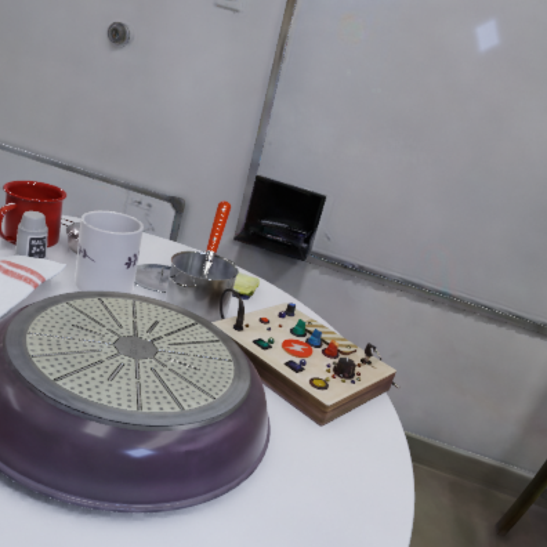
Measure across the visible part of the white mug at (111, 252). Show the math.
Actual span ≈ 7.9 cm
Opposite edges: (77, 249), (137, 255)
Span in the image = √((137 - 77)² + (255 - 249)²) = 60 px
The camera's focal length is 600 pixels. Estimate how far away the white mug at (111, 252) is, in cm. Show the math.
Distance from the camera = focal length · actual span / span in the image = 600 · 7.9 / 60 = 79.0 cm
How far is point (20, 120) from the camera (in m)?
1.744
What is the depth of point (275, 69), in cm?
152.0
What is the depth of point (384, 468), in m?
0.619
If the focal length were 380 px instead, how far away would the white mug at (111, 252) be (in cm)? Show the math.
Distance from the camera = focal length · actual span / span in the image = 380 · 7.9 / 60 = 50.0 cm
